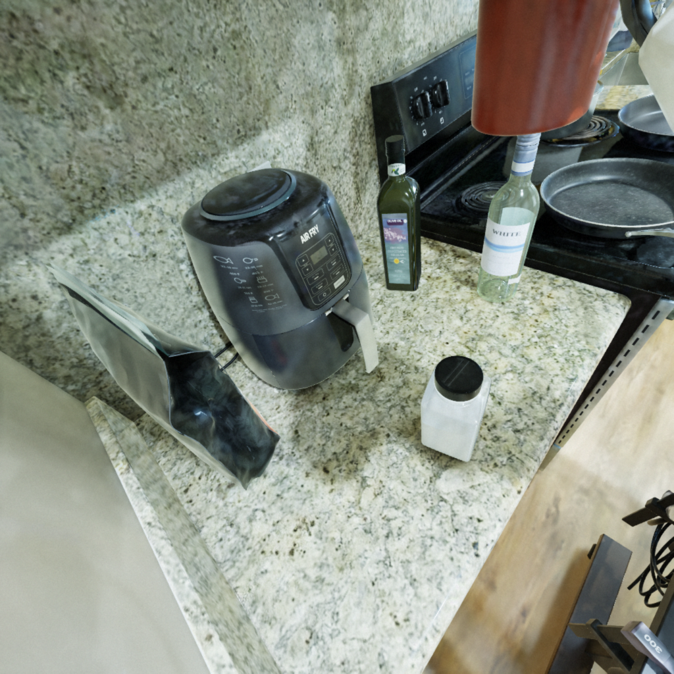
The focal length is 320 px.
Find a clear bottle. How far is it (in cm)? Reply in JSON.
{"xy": [498, 287], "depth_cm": 62.5}
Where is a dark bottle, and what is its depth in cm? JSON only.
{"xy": [405, 222], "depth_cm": 60.1}
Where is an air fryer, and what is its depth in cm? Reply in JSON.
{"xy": [289, 228], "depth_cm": 40.6}
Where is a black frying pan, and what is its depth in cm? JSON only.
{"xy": [619, 199], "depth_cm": 69.0}
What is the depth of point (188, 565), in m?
0.379
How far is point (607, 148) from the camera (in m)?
0.867
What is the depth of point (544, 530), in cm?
113.4
